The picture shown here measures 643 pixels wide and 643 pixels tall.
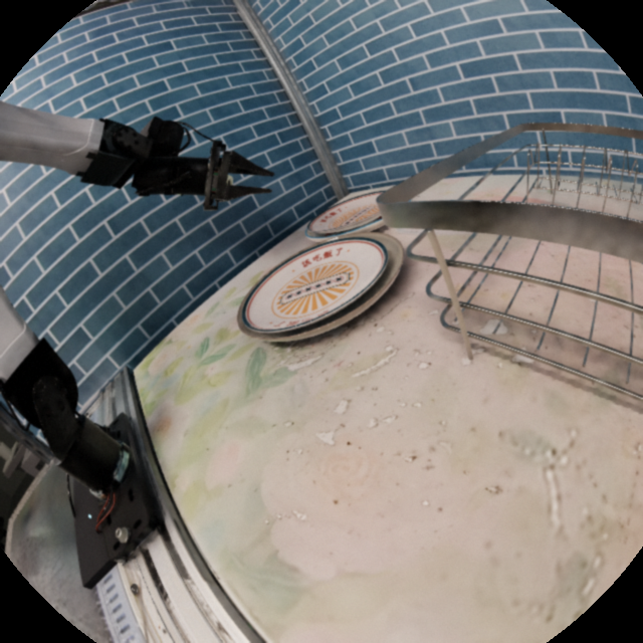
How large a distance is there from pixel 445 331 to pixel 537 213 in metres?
0.139

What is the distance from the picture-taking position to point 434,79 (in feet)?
1.214

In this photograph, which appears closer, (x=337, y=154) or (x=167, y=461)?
(x=167, y=461)

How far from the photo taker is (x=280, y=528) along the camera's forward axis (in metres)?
0.127

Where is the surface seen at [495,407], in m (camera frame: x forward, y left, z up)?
(0.130, -0.102, -0.050)

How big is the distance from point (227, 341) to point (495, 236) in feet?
1.156

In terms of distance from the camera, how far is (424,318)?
213 millimetres

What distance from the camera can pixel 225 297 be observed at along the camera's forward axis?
0.458 metres

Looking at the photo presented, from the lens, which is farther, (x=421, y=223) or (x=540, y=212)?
(x=421, y=223)

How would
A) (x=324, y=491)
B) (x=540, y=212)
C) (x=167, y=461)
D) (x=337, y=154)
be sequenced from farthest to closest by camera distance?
1. (x=337, y=154)
2. (x=167, y=461)
3. (x=324, y=491)
4. (x=540, y=212)

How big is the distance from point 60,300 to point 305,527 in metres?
0.539

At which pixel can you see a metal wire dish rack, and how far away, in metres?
(571, 232), 0.055 metres

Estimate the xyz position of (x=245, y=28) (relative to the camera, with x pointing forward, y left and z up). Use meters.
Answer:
(0.418, 0.216, 0.833)

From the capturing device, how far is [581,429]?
89mm

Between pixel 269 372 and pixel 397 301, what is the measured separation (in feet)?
0.447

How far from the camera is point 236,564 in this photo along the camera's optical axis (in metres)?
0.114

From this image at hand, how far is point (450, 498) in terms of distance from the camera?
0.105 meters

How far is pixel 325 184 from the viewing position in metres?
0.724

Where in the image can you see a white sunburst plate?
(345, 217)
